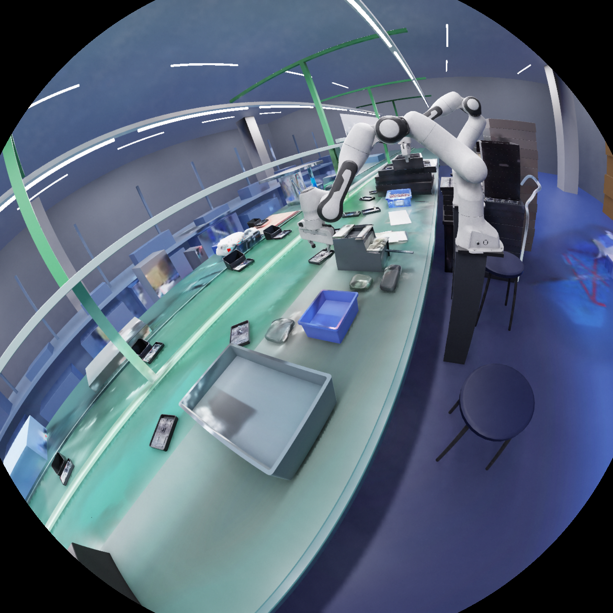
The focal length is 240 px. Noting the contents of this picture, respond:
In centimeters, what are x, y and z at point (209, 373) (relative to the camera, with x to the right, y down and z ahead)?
(-25.7, 17.6, 56.9)

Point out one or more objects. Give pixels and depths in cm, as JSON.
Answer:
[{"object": "blue tray", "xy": [333, 312], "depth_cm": 71.4}, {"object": "dark grey box", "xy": [359, 247], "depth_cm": 83.7}, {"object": "grey bin", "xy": [243, 391], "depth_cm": 53.5}]

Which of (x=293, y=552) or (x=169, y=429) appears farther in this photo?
(x=169, y=429)

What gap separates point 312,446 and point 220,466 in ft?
0.754

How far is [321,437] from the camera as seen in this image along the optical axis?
0.449m

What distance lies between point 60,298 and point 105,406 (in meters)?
0.675

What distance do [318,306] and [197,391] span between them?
438 mm

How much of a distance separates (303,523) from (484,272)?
1054 mm

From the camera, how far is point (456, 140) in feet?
1.836

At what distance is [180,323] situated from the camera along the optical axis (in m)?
1.069

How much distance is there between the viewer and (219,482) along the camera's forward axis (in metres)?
0.407

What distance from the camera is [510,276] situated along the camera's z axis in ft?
3.226

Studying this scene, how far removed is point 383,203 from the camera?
152.5cm

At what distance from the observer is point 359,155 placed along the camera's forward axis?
0.725 metres

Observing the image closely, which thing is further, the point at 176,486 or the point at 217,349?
the point at 217,349

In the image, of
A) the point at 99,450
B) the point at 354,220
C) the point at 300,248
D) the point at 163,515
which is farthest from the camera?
the point at 354,220

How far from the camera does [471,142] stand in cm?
86.7

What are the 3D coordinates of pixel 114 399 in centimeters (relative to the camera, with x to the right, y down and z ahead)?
(-85.9, 41.4, 74.7)
